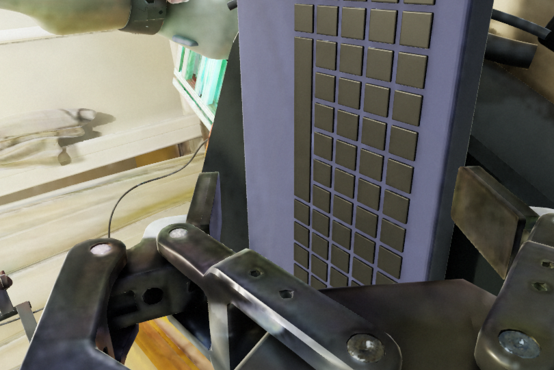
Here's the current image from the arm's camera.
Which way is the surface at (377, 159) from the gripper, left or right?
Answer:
Right
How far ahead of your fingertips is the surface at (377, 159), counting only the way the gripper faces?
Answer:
7.1 centimeters
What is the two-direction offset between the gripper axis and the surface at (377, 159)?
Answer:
3.9 centimeters right; 2.3 centimeters down
